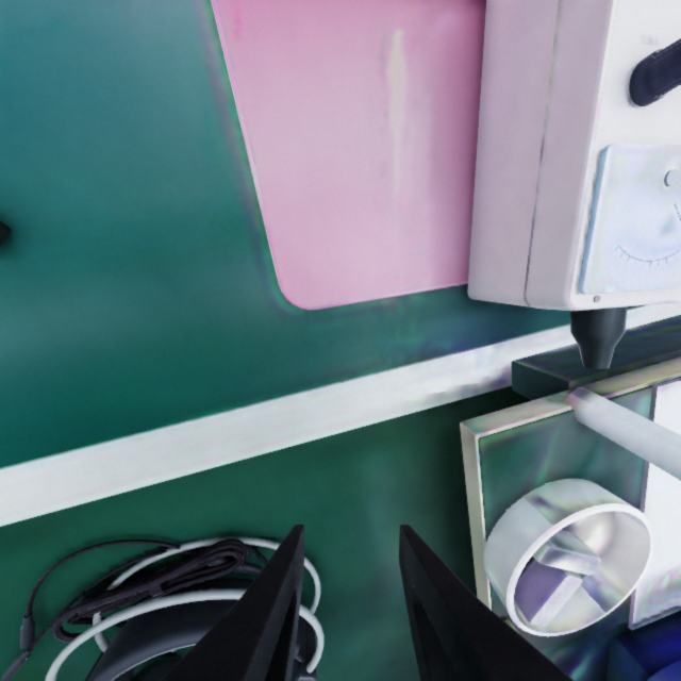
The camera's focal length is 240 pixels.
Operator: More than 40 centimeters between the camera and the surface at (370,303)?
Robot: no
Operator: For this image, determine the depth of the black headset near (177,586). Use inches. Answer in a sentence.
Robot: The depth of the black headset near (177,586) is 7.0 inches.
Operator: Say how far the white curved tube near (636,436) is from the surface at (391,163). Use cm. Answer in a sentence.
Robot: Measured in 3D, the distance from the white curved tube near (636,436) to the surface at (391,163) is 19.1 centimeters.
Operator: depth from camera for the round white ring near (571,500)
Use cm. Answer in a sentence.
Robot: The round white ring near (571,500) is at a depth of 12.7 centimeters.
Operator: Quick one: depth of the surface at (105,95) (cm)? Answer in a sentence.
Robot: The z-distance from the camera to the surface at (105,95) is 12.1 centimeters.
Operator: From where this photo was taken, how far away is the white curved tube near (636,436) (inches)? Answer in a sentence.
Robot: The distance from the camera to the white curved tube near (636,436) is 4.4 inches.
